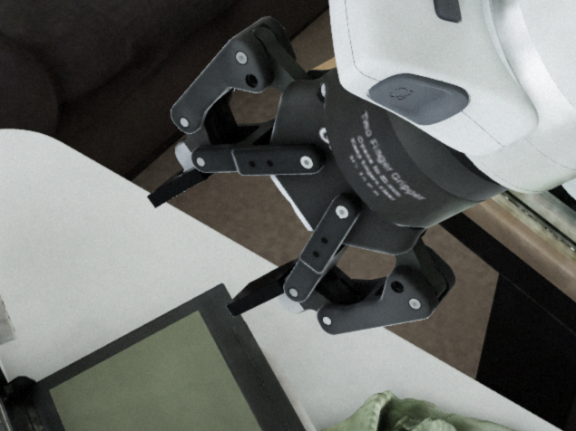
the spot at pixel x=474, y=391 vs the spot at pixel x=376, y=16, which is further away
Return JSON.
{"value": "spot at pixel x=474, y=391"}
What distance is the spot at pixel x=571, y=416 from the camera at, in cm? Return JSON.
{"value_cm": 119}
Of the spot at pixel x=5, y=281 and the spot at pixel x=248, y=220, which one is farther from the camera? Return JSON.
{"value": "spot at pixel x=248, y=220"}
